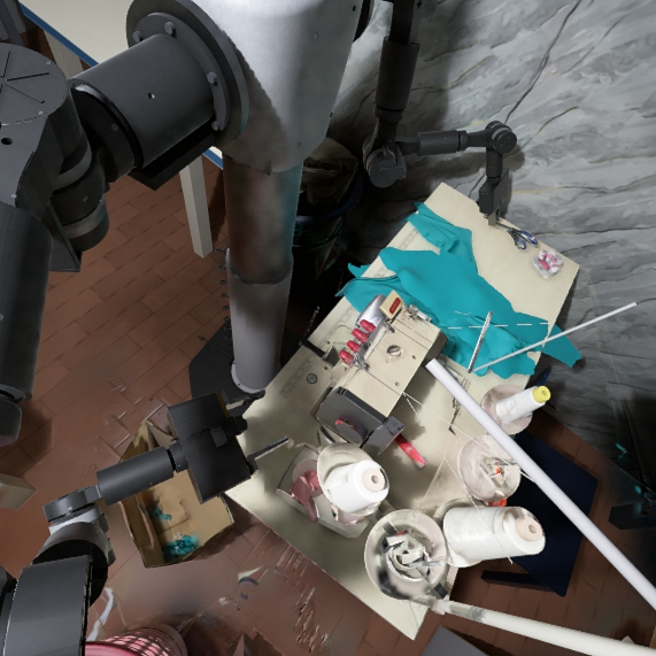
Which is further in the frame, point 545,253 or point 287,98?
point 545,253

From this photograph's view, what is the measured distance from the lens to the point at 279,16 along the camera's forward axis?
472mm

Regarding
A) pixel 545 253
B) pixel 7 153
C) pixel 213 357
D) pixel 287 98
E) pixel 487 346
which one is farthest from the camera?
pixel 213 357

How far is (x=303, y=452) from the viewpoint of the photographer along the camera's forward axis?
2.794 ft

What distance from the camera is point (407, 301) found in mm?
1162

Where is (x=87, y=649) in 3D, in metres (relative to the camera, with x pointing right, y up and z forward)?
(-0.461, -0.620, 0.790)

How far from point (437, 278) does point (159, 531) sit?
1.305m

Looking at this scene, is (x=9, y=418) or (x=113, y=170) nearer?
(x=9, y=418)

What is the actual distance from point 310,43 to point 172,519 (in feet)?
5.033

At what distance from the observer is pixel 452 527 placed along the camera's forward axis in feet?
2.193

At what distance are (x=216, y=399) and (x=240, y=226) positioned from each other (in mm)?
416

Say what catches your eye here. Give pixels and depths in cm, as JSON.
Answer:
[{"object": "teal fabric", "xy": [423, 280], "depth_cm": 118.5}, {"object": "thread stand", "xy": [476, 478], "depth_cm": 75.6}, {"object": "white thread cone", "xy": [352, 478], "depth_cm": 53.9}, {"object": "sewing machine handwheel", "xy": [360, 433], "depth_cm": 82.2}, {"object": "cream overlock machine", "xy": [375, 380], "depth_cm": 80.0}]

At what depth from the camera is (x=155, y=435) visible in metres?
1.459

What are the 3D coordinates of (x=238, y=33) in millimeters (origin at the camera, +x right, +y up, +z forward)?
(-104, 342, 479)

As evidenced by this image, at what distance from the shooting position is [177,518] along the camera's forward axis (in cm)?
149.4

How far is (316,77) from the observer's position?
23.35 inches

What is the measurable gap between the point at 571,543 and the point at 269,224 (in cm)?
131.2

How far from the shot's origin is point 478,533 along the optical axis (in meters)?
0.604
